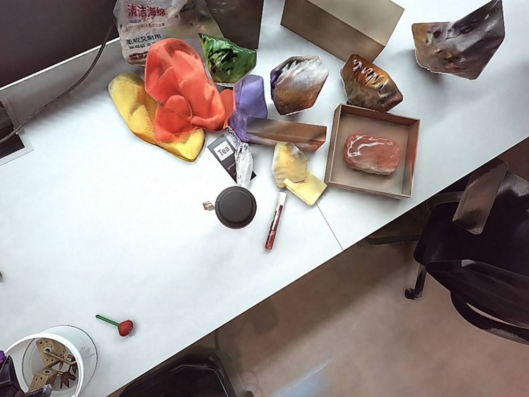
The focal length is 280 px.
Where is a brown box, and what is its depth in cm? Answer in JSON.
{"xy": [254, 125], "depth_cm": 59.9}
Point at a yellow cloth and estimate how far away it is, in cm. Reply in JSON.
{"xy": [139, 115], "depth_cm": 63.6}
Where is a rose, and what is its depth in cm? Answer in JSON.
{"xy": [124, 329], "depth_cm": 57.4}
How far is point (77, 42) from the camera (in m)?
0.606
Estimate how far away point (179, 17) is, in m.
0.562
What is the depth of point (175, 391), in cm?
115.7
